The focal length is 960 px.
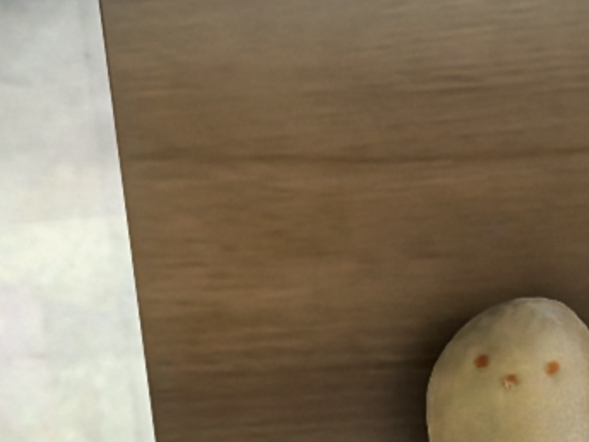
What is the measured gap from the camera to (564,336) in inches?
7.65

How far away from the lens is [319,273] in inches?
8.83

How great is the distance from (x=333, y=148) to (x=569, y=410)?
7.8 centimetres

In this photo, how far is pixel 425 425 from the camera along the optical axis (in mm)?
227

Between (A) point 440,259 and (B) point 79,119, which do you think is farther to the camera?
(B) point 79,119

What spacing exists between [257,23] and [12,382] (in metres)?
0.828

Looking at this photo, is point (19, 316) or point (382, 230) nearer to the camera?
point (382, 230)

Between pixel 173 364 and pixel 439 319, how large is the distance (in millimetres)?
64

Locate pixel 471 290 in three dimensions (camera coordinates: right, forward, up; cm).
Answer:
(4.2, 22.3, -1.6)

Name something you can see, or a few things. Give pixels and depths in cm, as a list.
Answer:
- beige oval toy (509, 370): 19.2 cm

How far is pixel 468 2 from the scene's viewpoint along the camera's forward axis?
0.708ft

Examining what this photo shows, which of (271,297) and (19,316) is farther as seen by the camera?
(19,316)

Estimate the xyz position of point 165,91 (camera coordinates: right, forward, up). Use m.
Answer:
(-0.029, 0.221, 0.029)

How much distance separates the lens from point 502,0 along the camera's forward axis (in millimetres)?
215

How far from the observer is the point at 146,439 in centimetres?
97.4

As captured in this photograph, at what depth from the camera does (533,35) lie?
0.216 metres

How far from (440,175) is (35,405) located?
2.732 ft

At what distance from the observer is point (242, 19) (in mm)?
219
